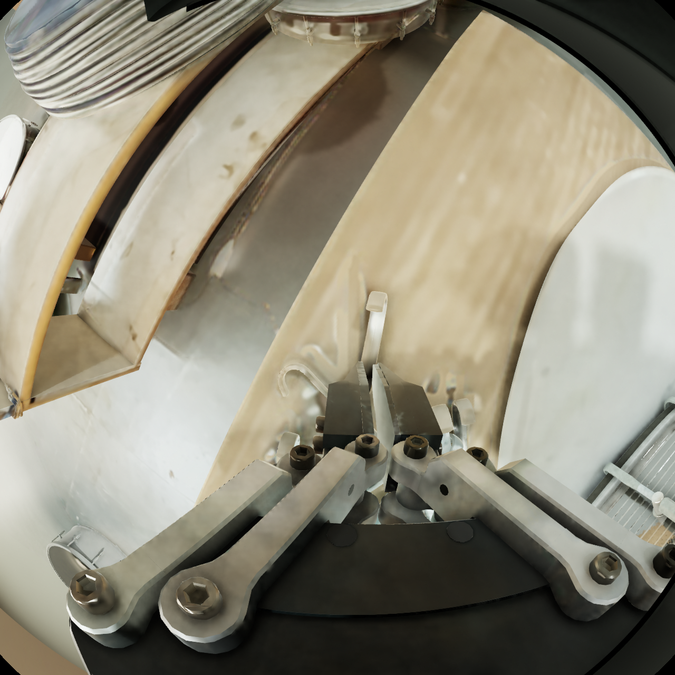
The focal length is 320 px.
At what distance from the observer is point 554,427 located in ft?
0.454

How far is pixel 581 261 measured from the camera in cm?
12.8

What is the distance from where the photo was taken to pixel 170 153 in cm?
43.6

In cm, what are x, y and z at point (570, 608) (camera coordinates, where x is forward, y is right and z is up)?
(2.3, 3.1, -3.6)

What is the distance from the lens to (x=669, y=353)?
0.440 ft

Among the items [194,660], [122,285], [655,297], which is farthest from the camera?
[122,285]

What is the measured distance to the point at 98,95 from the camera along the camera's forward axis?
0.160 m

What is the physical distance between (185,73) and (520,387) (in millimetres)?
360

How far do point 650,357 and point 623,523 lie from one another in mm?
105

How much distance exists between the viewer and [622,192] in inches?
4.74

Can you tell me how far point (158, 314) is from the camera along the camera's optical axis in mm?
461

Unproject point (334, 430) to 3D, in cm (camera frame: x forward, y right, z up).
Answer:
(7.5, -0.1, -2.2)

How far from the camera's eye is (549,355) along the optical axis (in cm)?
13.3

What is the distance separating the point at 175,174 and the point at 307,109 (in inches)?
9.78

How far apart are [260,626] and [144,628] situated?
0.59 inches

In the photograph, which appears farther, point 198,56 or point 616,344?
point 198,56

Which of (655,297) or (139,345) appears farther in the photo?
(139,345)
